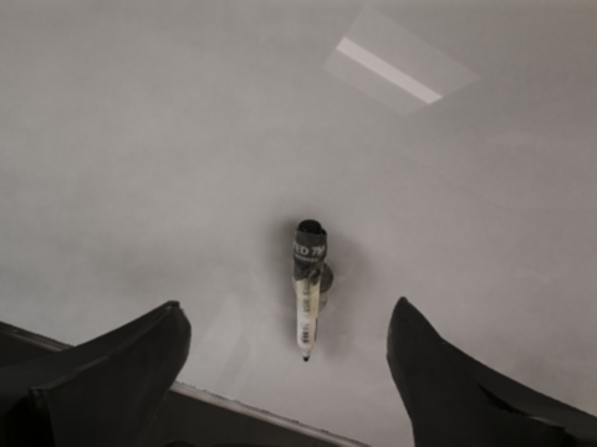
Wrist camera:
### So which is further, the spot at pixel (61, 55) or the spot at pixel (433, 243)? Use a full sentence.
Comparing the spot at pixel (433, 243) and the spot at pixel (61, 55), the more distant object is the spot at pixel (433, 243).

### If I'm looking through this camera, how far away is the whiteboard marker at (305, 260)? A rough figure will do. Use a full sentence.
From the viewpoint of this photo, the whiteboard marker at (305, 260) is 0.18 m away.

### Range to the spot at pixel (443, 361)? A rough figure will do. Use a full sentence.
Along the camera's viewing axis, the spot at pixel (443, 361) is 0.08 m out.

